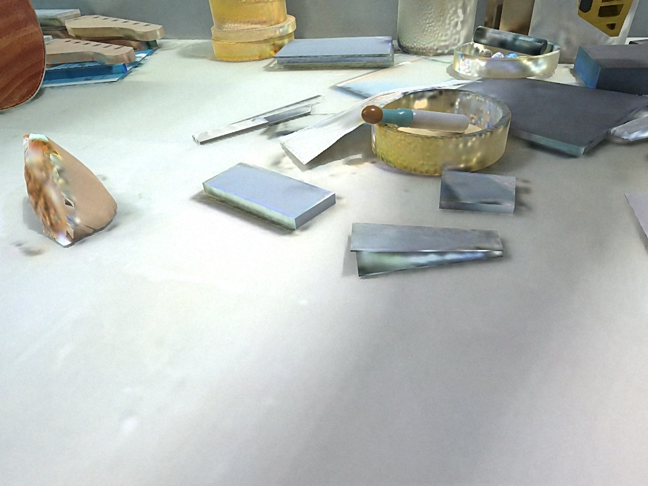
the crumpled orange-brown wedge @ (83, 211) depth value (metres)	0.227
the grey-blue tapered wedge @ (419, 243) camera distance (metres)	0.191
the surface at (233, 193) camera range (metres)	0.242
distance from camera to the blue-grey rectangular slab @ (312, 45) (metres)	0.487
distance the blue-grey rectangular slab @ (312, 45) to the surface at (126, 25) (metres)	0.303
range the blue-grey rectangular block @ (304, 203) to the grey-blue tapered wedge @ (419, 243) (metres)	0.069
the blue-grey rectangular block @ (304, 203) depth estimate (metres)	0.228
the surface at (305, 211) camera range (metres)	0.222
